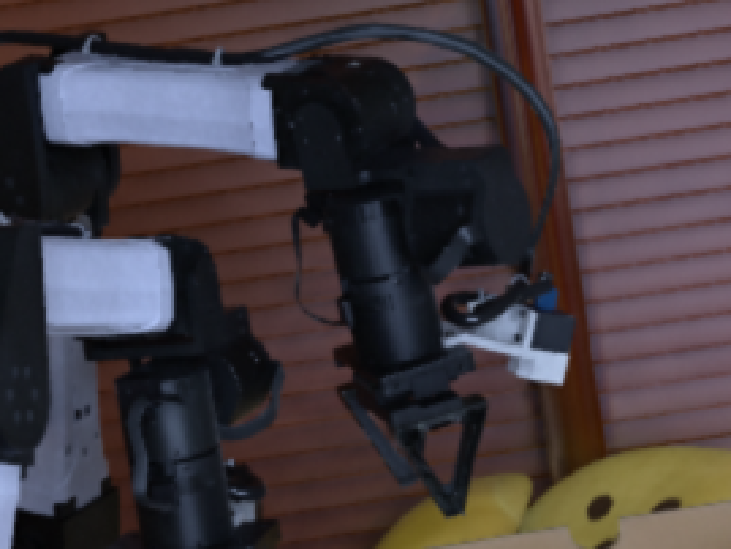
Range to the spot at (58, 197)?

The depth is 2.15 m.

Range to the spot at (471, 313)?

The depth is 2.05 m.

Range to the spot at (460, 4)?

The depth is 2.70 m.

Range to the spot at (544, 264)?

The depth is 2.70 m.

